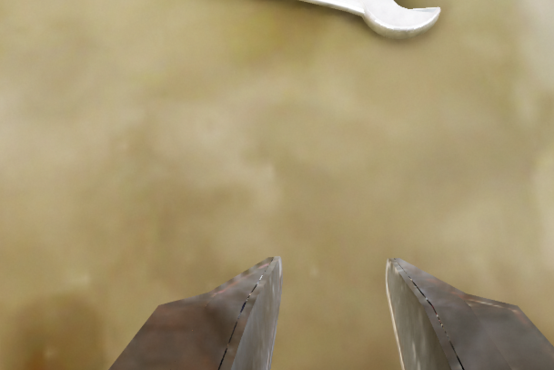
The point at (388, 0) is positioned to the gripper's right.
Looking down the gripper's axis, the fingertips are behind the point at (379, 10) by 9.8 centimeters.
The lateral offset of the point at (379, 10) from the gripper fingertips is 1.9 centimeters to the right.
For pointing at the point at (388, 0), the required shift in the wrist image is up.
The along-axis distance from the fingertips to the point at (388, 0) works out to 10.0 centimeters.
